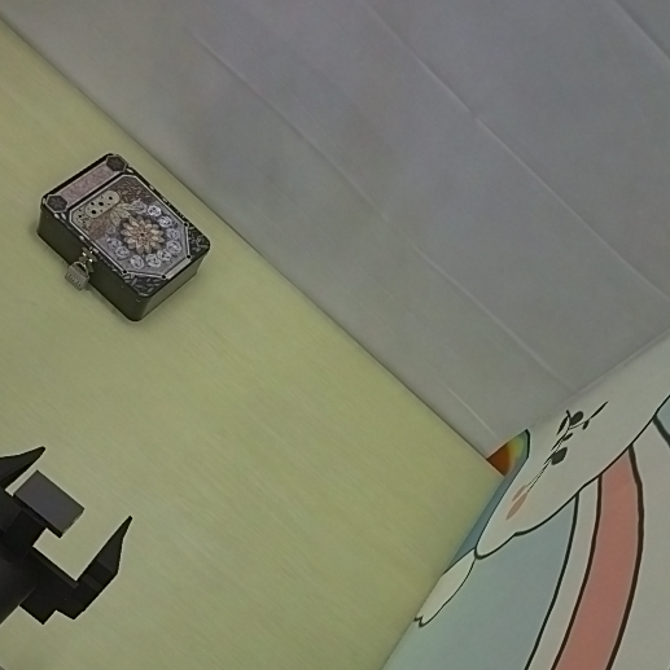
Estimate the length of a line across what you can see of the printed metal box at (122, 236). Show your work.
Actual size ~ 18.2 cm
Endpoints: (64, 181), (177, 288)
Size in the image = sqrt((177 - 64)**2 + (288 - 181)**2) = 156 px
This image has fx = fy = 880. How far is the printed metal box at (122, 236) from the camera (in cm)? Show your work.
Depth = focal length * actual size / size in the image = 880 * 18.2 / 156 = 102.7 cm
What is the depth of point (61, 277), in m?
1.080
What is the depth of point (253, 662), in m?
1.006
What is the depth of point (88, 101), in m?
1.192
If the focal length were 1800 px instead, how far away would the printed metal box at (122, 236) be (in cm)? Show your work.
Depth = focal length * actual size / size in the image = 1800 * 18.2 / 156 = 210.0 cm
